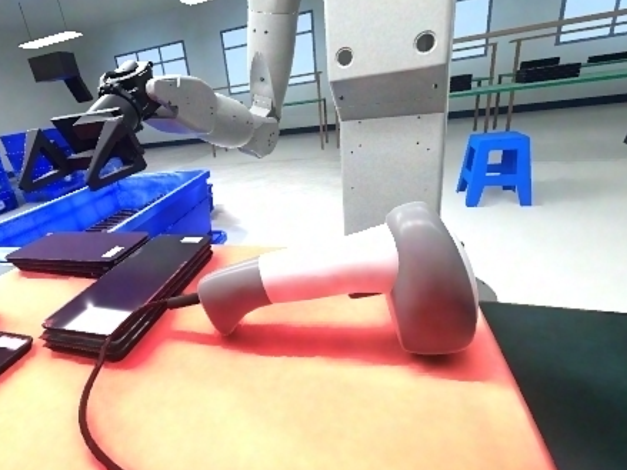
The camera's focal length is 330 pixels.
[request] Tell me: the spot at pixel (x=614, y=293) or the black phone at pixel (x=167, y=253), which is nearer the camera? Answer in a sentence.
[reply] It looks like the black phone at pixel (x=167, y=253) is nearer.
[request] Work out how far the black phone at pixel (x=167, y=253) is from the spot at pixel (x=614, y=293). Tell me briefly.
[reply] About 1.938 m apart.
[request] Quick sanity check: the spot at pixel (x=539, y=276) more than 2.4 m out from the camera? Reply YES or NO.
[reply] NO
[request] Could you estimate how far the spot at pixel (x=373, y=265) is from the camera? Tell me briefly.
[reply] 0.199 m.
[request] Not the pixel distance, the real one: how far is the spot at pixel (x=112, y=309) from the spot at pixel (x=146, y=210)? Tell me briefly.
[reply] 0.539 m
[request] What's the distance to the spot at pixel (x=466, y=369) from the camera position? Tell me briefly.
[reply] Close to 0.221 m.
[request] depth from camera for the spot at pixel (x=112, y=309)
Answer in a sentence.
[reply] The depth is 0.231 m.
